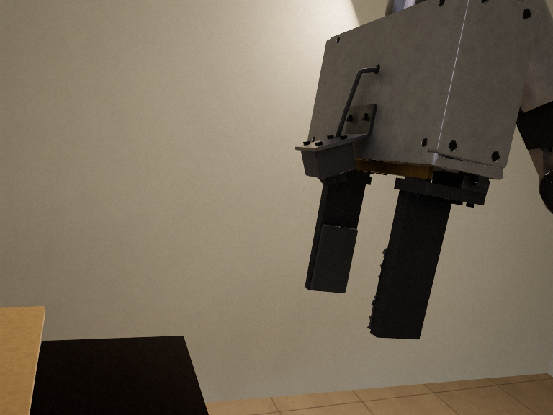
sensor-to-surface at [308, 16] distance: 1.87 m
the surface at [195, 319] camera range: 2.03 m
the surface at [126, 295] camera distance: 1.91 m
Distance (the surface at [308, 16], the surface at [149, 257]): 1.12 m
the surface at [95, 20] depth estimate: 1.64 m
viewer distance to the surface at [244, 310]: 2.10 m
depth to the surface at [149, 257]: 1.90 m
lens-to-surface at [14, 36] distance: 1.57 m
